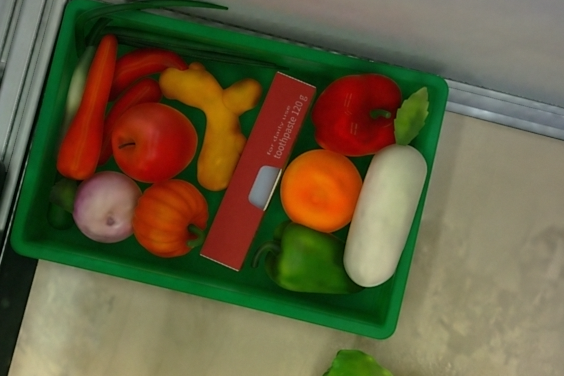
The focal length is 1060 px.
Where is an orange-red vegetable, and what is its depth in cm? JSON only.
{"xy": [88, 127], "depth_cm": 100.6}
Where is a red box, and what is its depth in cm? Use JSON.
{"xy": [276, 130], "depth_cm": 100.4}
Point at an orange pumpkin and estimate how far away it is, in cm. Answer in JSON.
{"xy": [164, 208], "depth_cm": 98.0}
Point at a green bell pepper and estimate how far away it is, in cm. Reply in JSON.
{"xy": [303, 249], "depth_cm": 97.7}
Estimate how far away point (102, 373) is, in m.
1.053
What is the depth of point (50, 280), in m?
1.061
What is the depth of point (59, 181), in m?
1.012
